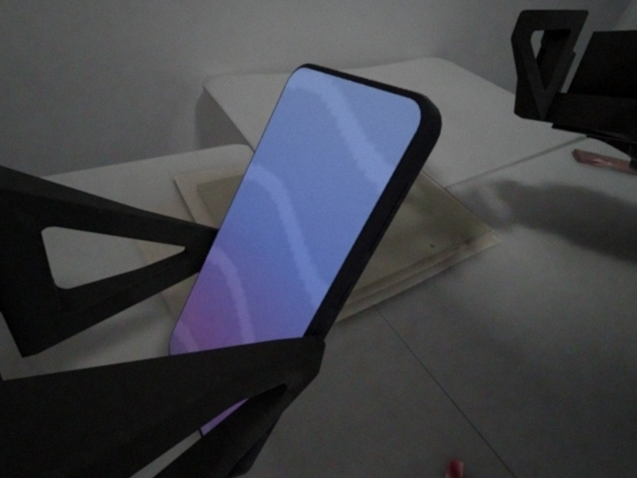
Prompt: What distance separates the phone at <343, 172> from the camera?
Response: 100 mm.

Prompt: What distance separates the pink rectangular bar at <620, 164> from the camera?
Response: 518 mm.

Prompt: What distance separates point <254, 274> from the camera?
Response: 122 mm.

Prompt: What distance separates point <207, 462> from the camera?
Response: 84 mm.

